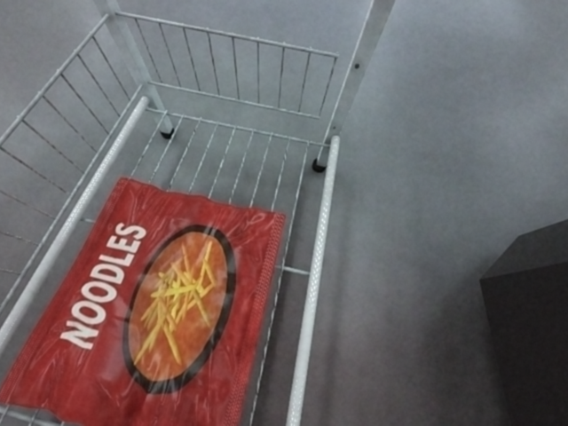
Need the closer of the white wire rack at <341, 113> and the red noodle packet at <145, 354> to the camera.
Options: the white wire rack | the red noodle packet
the red noodle packet
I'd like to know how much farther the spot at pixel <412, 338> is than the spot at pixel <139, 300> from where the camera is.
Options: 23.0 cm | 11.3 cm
11.3 cm
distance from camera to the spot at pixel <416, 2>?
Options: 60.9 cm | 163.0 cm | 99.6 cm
60.9 cm
